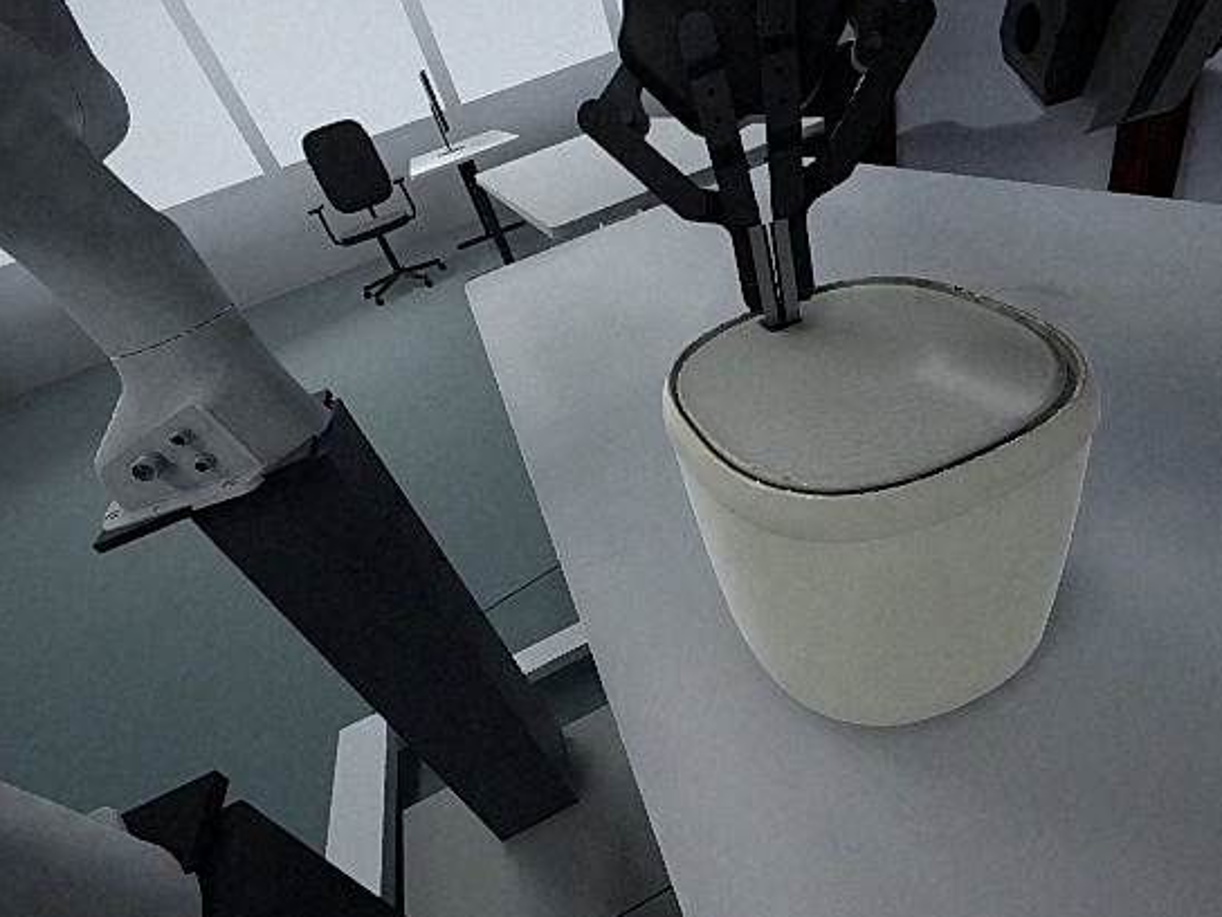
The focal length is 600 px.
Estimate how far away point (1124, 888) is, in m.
0.18
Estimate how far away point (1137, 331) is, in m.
0.39
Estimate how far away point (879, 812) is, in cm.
21.3
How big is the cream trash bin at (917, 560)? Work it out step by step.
Real span ≈ 16.9 cm
Edge pixels: (839, 281), (980, 696)
Apparent span = √((980 − 839)² + (696 − 281)²) = 438 px
